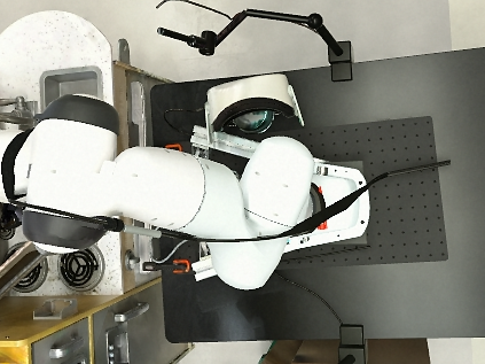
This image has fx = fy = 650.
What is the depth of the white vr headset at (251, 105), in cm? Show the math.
Physical size: about 19.4 cm
Edge pixels: (205, 115), (295, 97)
Size in pixels = sqrt((295 - 205)^2 + (115 - 97)^2) = 92 px
Distance = focal length * physical size / size in pixels = 650 * 19.4 / 92 = 137.1 cm
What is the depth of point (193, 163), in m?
0.896
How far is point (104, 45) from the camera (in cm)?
175.1
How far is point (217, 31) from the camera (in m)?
2.274
